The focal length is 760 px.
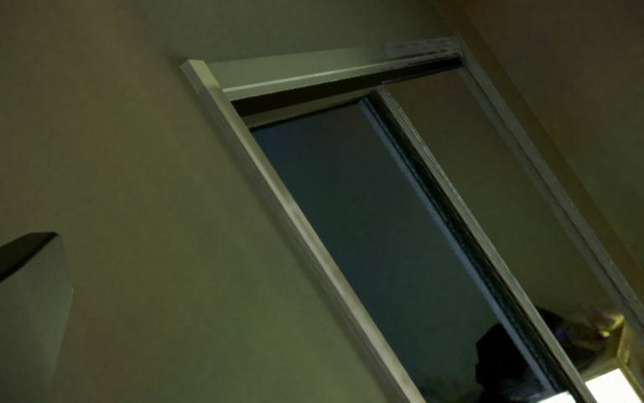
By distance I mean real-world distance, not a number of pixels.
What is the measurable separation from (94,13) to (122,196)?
35.4cm

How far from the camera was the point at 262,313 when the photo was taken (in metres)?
1.137

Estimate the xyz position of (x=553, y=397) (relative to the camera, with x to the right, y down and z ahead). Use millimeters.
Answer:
(587, 496, 1916)

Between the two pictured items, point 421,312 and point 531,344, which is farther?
point 531,344

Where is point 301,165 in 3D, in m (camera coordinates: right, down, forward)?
(-0.043, -0.074, 1.580)

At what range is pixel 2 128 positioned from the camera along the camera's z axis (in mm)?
950

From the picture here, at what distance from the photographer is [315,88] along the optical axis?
1.717 metres

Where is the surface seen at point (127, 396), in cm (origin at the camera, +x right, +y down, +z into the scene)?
(-22.5, 22.6, 87.7)

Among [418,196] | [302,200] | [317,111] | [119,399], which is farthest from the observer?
[418,196]

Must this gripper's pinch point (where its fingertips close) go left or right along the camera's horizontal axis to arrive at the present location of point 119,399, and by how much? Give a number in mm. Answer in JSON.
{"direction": "left", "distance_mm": 239}

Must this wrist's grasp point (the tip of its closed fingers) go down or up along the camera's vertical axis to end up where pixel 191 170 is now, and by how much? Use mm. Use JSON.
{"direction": "up", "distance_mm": 55}

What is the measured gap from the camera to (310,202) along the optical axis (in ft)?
5.018

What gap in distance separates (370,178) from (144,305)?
0.908m

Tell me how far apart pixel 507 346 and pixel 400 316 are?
450 millimetres

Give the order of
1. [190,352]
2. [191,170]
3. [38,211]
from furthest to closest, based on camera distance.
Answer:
[191,170] > [190,352] > [38,211]

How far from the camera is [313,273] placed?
129.5 cm

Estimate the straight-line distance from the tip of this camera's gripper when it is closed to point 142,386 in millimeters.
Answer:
849

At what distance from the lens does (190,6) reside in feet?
4.803

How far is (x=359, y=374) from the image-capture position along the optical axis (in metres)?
1.240

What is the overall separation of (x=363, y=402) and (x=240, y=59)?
2.319 feet

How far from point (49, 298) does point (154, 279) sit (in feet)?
3.060

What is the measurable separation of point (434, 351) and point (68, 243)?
2.937 ft

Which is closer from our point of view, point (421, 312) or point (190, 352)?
point (190, 352)

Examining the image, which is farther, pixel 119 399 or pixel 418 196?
pixel 418 196

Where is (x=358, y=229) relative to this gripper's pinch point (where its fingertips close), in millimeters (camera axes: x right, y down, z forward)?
(71, 53, 1510)

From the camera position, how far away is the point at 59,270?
0.341 feet

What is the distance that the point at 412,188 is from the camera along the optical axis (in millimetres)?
1946
